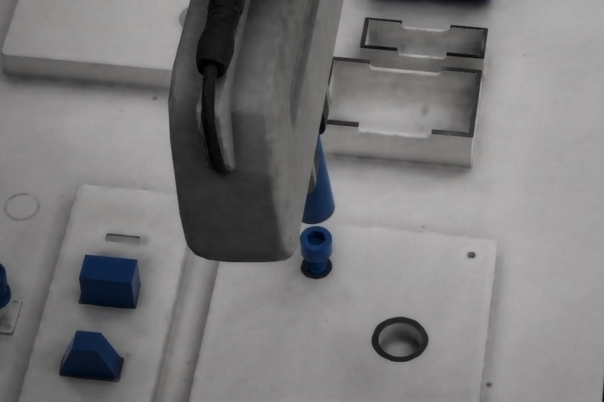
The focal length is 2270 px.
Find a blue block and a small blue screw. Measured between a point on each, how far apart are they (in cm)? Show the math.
Blue block: at (86, 347), depth: about 86.9 cm
Small blue screw: at (314, 239), depth: about 90.7 cm
Difference in the image plane: about 9.5 cm
Depth difference = 90.7 - 86.9 = 3.8 cm
Total distance = sqrt(difference in the image plane^2 + depth difference^2) = sqrt(9.5^2 + 3.8^2) = 10.2 cm
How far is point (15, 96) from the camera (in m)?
0.99
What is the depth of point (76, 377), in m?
0.88
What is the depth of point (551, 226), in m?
0.94
